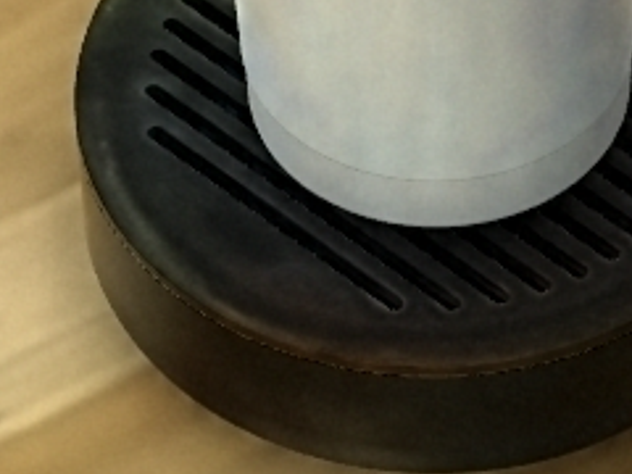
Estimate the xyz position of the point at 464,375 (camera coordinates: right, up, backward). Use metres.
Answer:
(0.024, -0.022, -1.209)

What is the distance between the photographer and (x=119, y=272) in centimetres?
123.8

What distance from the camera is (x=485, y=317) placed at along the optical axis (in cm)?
121.3

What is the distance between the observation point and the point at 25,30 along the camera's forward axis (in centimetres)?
129.8

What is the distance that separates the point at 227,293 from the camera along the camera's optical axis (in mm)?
1218

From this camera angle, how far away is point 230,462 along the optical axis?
123.4cm

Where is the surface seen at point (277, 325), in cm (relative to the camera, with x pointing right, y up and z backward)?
(-0.6, -1.4, -121.3)

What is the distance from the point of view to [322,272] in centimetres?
122.0

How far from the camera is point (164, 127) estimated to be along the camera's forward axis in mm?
1242

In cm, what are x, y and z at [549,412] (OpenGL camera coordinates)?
(3.8, -2.9, -122.0)

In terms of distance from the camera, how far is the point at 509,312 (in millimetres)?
1214

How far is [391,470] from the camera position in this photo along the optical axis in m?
1.23
